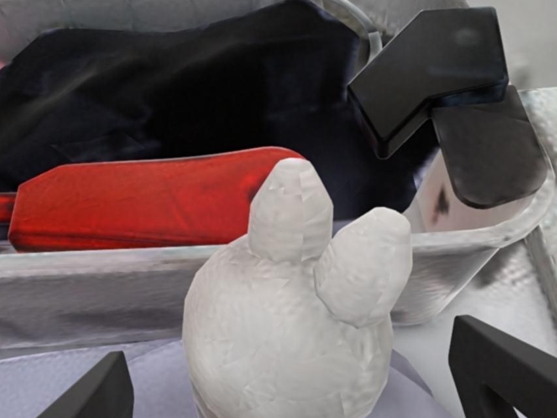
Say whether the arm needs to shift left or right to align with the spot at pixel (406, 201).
Right
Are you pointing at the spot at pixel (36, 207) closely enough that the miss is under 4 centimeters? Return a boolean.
False
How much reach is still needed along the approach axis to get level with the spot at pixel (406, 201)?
0.049 meters
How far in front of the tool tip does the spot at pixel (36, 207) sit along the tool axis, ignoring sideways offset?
0.046 meters
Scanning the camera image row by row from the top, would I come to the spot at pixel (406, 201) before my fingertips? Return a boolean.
True
